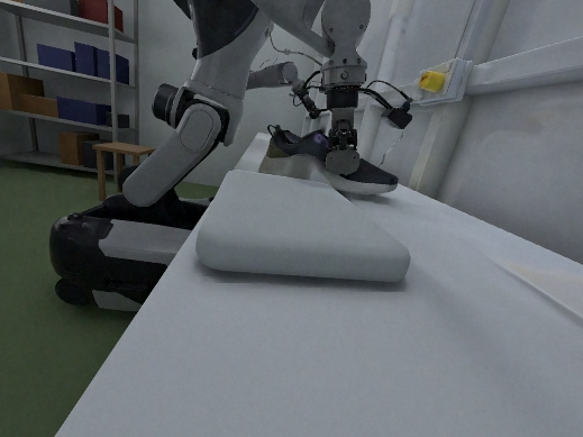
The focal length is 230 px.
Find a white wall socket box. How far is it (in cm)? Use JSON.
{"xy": [456, 66], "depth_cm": 54.6}
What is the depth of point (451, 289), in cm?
19.2
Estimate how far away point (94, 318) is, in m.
0.916
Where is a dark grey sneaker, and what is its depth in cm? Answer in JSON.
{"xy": [300, 160], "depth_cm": 43.3}
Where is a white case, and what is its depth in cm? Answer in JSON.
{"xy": [256, 203], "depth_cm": 21.0}
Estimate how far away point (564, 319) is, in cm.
18.1
